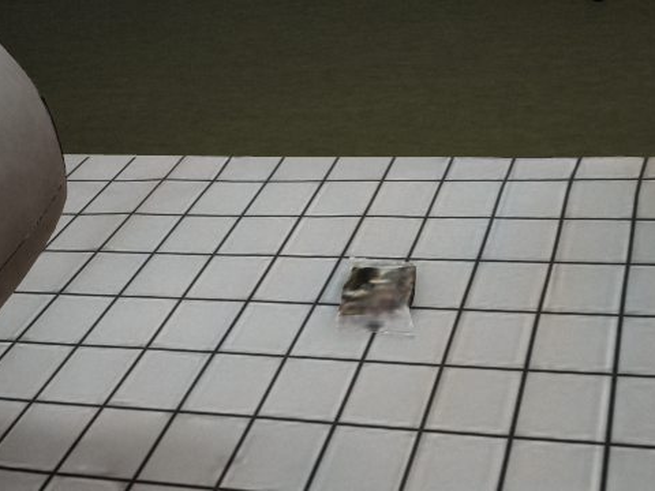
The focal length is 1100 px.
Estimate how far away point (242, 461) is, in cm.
46.2
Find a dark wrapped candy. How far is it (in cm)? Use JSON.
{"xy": [366, 303], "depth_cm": 54.9}
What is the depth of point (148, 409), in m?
0.506
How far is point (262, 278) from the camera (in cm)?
59.9
